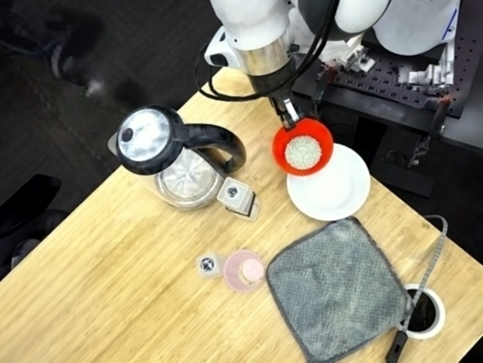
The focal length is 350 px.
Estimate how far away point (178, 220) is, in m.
0.777
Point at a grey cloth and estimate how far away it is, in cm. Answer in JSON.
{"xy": [357, 307], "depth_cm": 64.4}
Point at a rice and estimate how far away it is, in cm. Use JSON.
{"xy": [304, 147], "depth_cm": 66.7}
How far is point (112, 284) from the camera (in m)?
0.767
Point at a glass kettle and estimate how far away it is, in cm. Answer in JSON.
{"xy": [177, 165], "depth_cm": 57.9}
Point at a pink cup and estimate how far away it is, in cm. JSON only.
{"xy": [241, 268], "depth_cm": 71.6}
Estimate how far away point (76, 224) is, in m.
0.827
